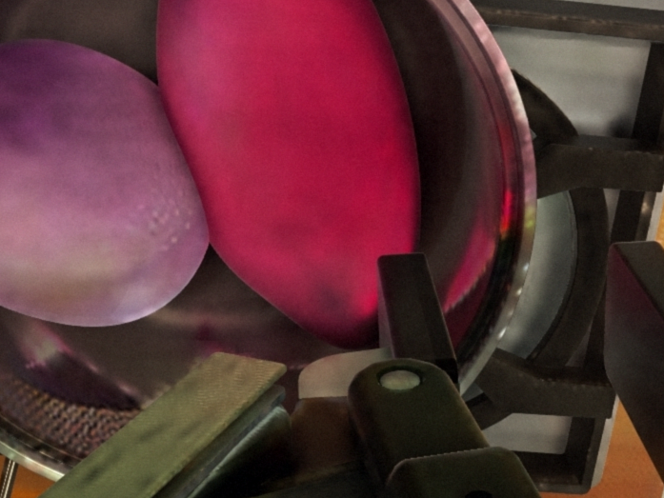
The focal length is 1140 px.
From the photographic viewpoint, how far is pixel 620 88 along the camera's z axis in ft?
0.964

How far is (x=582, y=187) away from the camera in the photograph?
0.290 metres

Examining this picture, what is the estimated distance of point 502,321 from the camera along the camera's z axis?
224mm

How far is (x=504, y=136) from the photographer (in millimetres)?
213

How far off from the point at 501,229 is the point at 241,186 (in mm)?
52

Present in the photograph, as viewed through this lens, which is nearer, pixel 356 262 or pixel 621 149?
pixel 356 262

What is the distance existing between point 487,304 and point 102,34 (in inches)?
4.29

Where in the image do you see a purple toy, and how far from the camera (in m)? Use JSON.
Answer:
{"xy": [96, 239], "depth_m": 0.221}

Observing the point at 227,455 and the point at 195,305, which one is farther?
the point at 195,305

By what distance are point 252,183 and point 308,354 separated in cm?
6.6

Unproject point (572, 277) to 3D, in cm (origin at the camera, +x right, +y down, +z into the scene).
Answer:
(6.3, 0.8, 30.2)

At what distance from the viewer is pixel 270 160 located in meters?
0.226

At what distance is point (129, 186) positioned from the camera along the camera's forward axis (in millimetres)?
222

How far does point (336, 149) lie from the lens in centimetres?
22.7

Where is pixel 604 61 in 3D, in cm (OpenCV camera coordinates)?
(6.9, -4.8, 29.1)

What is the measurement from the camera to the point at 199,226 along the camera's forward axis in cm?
23.6

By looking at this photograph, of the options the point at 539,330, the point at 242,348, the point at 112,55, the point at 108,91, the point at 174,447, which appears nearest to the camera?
the point at 174,447

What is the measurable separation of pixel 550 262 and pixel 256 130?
0.117 metres
